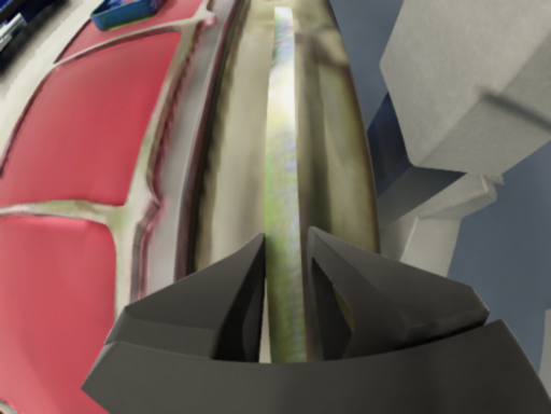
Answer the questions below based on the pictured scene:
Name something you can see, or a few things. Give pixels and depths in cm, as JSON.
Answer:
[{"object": "long olive-green strip", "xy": [291, 305], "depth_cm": 9.5}]

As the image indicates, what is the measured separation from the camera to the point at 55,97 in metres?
0.172

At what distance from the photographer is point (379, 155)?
1.089ft

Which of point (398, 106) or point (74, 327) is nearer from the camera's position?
point (74, 327)

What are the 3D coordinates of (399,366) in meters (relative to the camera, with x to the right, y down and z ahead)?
(0.016, 0.021, 0.024)

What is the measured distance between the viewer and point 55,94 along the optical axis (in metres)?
0.174

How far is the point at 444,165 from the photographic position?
0.686ft

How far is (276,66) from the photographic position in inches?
5.43

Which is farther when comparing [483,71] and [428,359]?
[483,71]

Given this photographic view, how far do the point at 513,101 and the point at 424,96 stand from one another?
0.091 m

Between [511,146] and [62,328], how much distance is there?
1.341 feet

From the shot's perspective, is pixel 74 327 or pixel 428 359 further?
pixel 74 327

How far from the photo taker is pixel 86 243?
12.4 cm

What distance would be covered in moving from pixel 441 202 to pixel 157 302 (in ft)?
1.936

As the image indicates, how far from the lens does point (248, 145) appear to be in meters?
0.169

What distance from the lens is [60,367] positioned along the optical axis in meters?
0.094

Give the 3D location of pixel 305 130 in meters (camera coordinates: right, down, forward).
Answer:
(0.022, -0.056, 0.173)

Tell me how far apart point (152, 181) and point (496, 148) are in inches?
11.78
